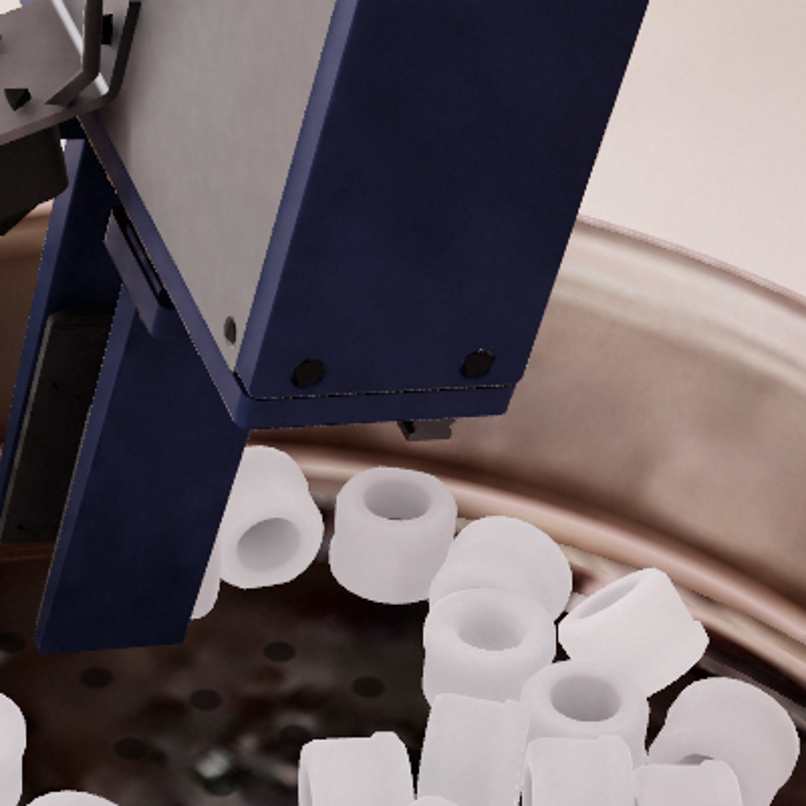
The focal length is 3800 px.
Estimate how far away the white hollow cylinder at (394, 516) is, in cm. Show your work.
Real size ≈ 2.6 cm
Endpoints: (382, 602), (402, 469)
Size in the image = √((402 − 382)² + (602 − 469)²) = 134 px
Distance = focal length × real size ÷ size in the image = 3800 × 2.6 ÷ 134 = 73.7 cm
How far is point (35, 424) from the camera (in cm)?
65.1
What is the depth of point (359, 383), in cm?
54.4
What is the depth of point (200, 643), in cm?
70.6
